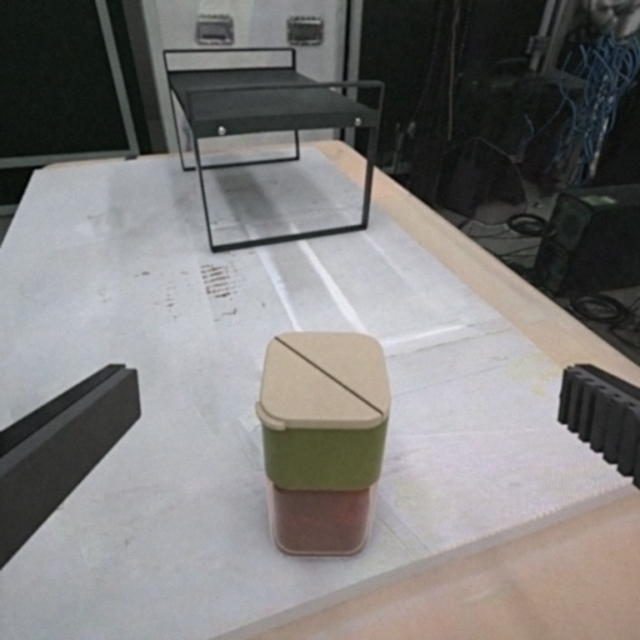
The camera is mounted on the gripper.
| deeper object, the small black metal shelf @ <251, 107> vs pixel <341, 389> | small black metal shelf @ <251, 107> |
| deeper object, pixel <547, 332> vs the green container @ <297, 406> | pixel <547, 332> |
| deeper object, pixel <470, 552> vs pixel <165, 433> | pixel <165, 433> |
